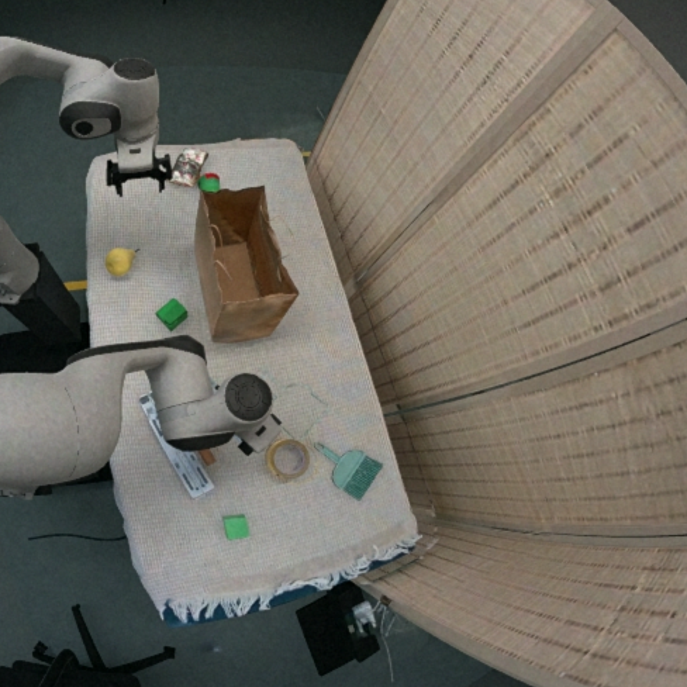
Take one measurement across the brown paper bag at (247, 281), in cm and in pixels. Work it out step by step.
Physical size: about 36.4 cm
Edges: (238, 190), (253, 338)
Size in the image = sqrt((253 - 238)^2 + (338 - 190)^2) = 149 px
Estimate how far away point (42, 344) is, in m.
1.225
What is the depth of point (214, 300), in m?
0.791
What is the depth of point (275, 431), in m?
0.641
